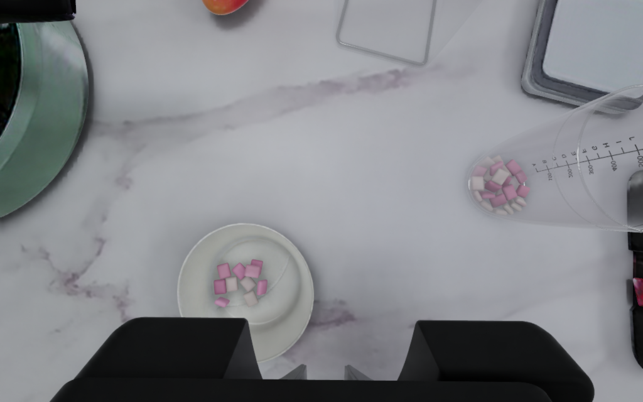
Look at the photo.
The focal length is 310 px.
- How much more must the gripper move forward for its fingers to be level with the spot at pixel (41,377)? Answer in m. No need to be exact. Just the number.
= 0.12
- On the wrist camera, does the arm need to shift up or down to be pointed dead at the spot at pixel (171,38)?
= up
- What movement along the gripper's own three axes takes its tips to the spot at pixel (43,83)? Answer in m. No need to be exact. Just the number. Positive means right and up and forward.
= -0.24, 0.12, 0.18
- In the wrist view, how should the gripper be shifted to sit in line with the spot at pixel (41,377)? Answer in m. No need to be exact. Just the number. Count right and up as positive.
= -0.28, -0.15
